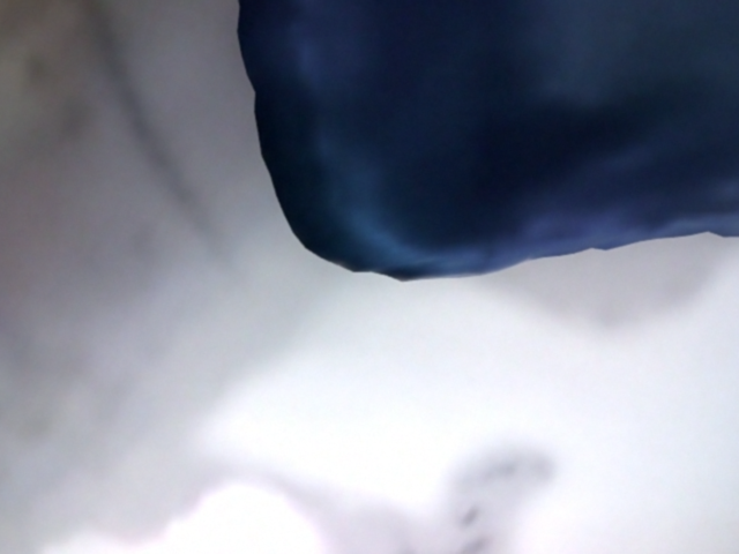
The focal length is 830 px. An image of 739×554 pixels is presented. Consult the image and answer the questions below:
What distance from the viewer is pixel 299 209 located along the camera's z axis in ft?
0.419

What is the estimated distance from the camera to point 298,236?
12.9cm

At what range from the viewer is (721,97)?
133 mm

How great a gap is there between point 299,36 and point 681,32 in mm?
59

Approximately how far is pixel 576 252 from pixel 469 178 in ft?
0.082

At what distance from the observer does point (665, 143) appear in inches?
5.30

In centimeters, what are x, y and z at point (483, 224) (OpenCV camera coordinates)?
(1.8, -0.8, 13.1)

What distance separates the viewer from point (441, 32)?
0.395 ft

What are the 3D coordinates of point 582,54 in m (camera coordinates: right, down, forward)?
(0.033, -0.034, 0.129)

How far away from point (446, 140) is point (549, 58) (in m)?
0.020

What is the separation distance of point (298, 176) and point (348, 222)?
0.011 meters

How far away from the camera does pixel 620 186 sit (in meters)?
0.136

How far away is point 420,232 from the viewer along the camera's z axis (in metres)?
0.130

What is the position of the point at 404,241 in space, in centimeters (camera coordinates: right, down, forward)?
(0.6, -0.6, 13.0)

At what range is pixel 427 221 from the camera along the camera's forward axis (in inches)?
5.10

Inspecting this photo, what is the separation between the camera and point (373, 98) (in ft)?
0.403

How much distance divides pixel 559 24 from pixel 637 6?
0.52 inches
